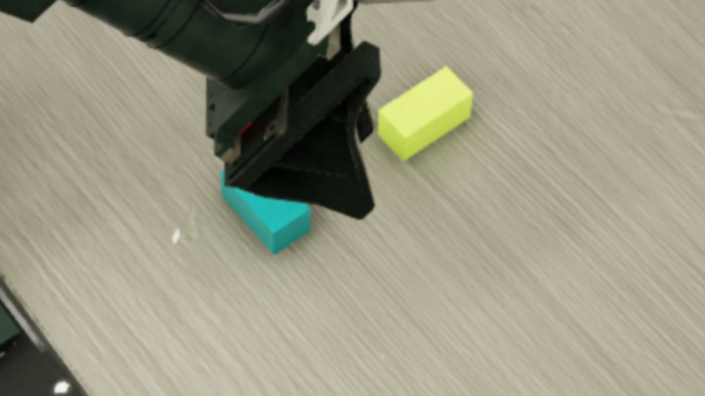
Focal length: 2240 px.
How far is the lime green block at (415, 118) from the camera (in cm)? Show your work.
Physical span ≈ 5.7 cm
Edge pixels: (384, 140), (466, 85)
Span in pixels = √((466 − 384)² + (140 − 85)²) = 99 px
Distance = focal length × physical span ÷ span in pixels = 2240 × 5.7 ÷ 99 = 129.0 cm
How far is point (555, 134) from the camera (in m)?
1.301
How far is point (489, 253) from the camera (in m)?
1.255
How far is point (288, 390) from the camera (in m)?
1.207
